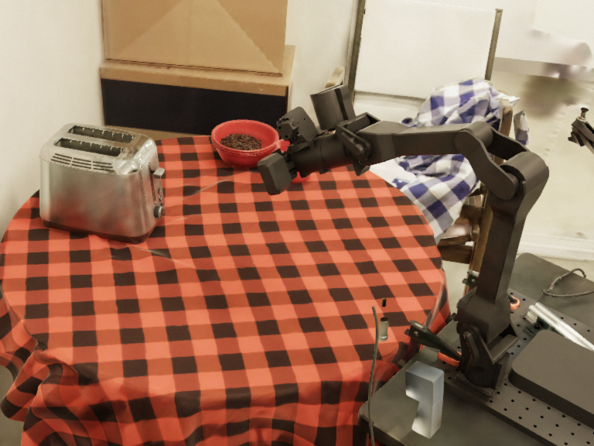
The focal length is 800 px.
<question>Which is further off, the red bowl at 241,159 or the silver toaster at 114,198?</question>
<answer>the red bowl</answer>
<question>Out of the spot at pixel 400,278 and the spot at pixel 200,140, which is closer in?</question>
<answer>the spot at pixel 400,278</answer>
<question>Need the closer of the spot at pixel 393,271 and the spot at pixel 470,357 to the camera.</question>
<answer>the spot at pixel 470,357</answer>
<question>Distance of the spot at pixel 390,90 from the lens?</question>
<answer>~2.59 m</answer>
